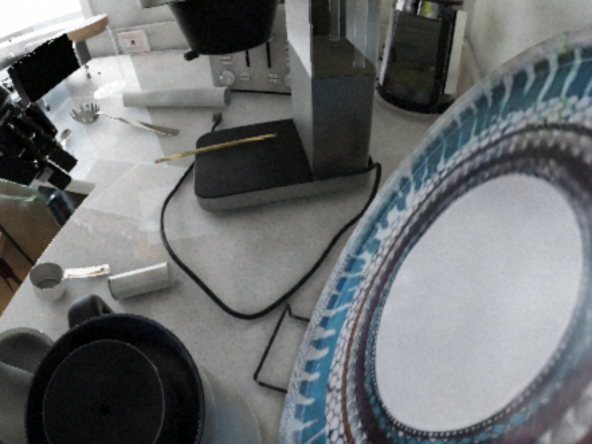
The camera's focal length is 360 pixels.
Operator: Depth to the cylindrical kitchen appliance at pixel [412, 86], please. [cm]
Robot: 62.2 cm
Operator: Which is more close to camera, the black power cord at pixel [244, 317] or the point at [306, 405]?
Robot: the point at [306, 405]
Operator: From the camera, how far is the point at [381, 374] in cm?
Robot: 22.6 cm
